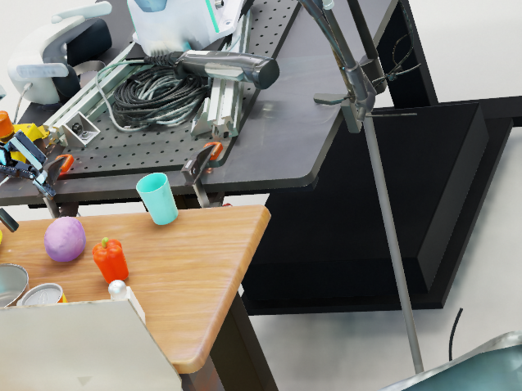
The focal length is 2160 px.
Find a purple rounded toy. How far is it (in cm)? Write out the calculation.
Position in the image: (58, 238)
Edges: (65, 216), (65, 261)
Span in the image = 261 - 216 = 45 px
True span ≈ 6.7 cm
Distance = focal length * true span / span in the image = 2160 * 6.7 / 45 = 321.6 cm
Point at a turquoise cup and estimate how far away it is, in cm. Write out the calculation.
Position in the image: (155, 191)
Edges: (147, 175), (172, 221)
Span in the image = sqrt((172 - 147)^2 + (221 - 175)^2) = 52 px
True span ≈ 7.8 cm
Distance = focal length * true span / span in the image = 2160 * 7.8 / 52 = 324.0 cm
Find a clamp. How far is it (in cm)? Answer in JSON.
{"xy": [197, 164], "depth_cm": 326.2}
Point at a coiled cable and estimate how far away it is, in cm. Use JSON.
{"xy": [168, 83], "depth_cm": 349.5}
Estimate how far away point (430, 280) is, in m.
3.983
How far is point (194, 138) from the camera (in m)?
3.371
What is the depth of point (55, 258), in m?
3.208
